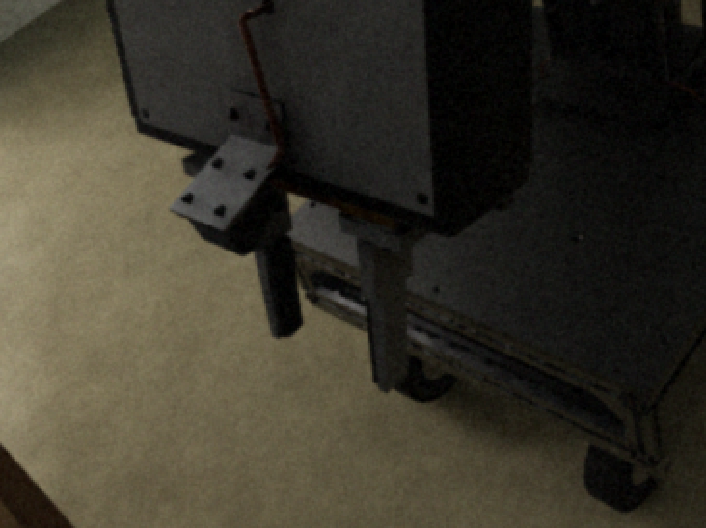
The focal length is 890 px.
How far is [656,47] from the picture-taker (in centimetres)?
101.9

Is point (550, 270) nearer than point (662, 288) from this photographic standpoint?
No

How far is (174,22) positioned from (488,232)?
74.5 centimetres

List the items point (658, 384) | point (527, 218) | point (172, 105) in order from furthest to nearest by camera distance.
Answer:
1. point (527, 218)
2. point (658, 384)
3. point (172, 105)

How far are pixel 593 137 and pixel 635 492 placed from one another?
1.425 feet

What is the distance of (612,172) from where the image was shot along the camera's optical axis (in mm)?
1018

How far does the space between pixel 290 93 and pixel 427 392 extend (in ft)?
3.44

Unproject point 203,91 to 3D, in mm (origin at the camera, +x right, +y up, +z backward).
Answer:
(-52, 60, -305)

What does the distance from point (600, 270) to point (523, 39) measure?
0.70 metres

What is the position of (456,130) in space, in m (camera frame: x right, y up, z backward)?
(0.028, 0.037, -0.243)

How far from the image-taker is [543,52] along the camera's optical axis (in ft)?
4.00

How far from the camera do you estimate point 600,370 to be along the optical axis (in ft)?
2.76

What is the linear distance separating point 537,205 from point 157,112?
29.21 inches

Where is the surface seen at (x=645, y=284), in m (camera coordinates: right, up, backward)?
(0.288, -0.019, -0.895)

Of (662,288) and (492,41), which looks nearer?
(492,41)

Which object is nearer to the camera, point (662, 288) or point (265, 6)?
point (265, 6)

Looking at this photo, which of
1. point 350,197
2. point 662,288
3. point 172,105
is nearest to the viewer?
point 350,197

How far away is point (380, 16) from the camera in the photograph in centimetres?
23.6

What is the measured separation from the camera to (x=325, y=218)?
1110 mm

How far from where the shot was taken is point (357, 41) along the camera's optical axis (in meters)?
0.25

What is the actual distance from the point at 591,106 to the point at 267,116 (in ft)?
2.87

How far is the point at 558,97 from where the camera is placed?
1.12 meters

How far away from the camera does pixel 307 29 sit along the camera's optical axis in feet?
0.84
